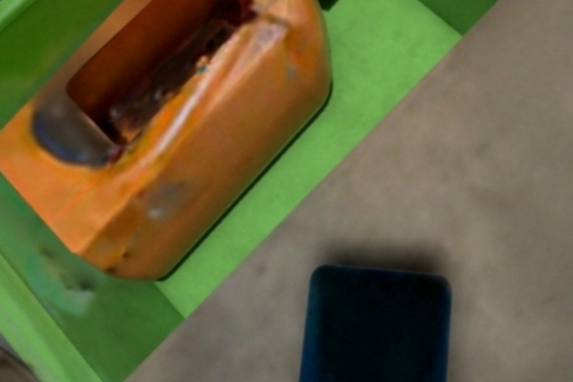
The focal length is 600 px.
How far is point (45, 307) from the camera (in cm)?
27.1
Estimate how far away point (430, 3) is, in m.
0.356
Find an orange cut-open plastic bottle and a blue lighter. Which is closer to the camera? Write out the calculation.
Orange cut-open plastic bottle: at (192, 120), depth ≈ 29.2 cm
Blue lighter: at (391, 373), depth ≈ 9.9 cm
Compare the depths: 9.9 < 29.2
Answer: blue lighter
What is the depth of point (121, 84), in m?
0.360
